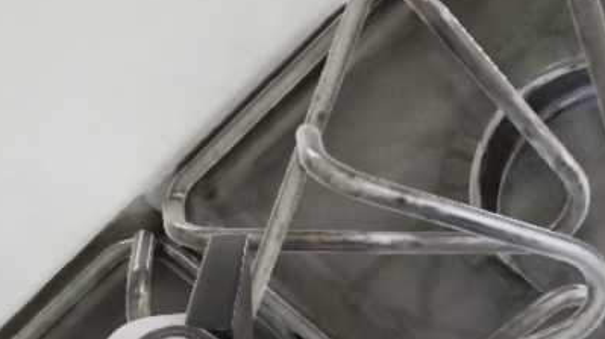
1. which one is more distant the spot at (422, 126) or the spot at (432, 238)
the spot at (422, 126)
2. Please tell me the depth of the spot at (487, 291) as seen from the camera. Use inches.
12.2in
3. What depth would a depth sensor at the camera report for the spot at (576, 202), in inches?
9.3in
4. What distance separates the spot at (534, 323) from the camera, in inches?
9.8in
